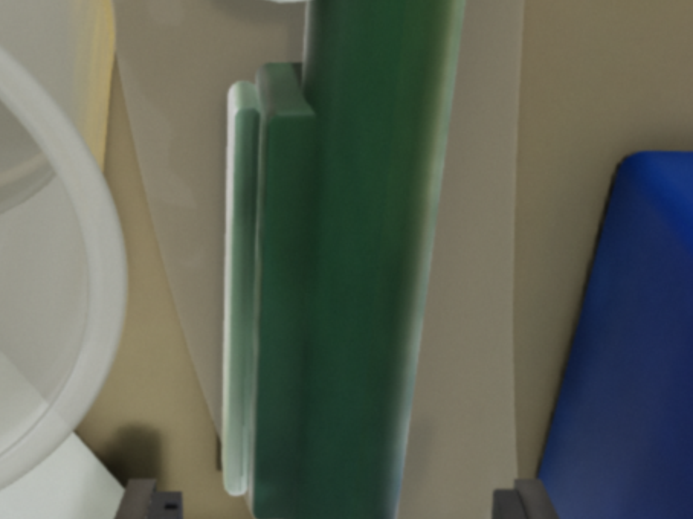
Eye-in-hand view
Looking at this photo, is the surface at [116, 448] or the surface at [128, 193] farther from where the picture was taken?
surface at [116, 448]
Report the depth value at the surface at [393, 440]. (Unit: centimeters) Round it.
16
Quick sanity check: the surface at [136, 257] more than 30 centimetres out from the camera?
Nope
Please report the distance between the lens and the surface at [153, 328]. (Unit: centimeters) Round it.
17
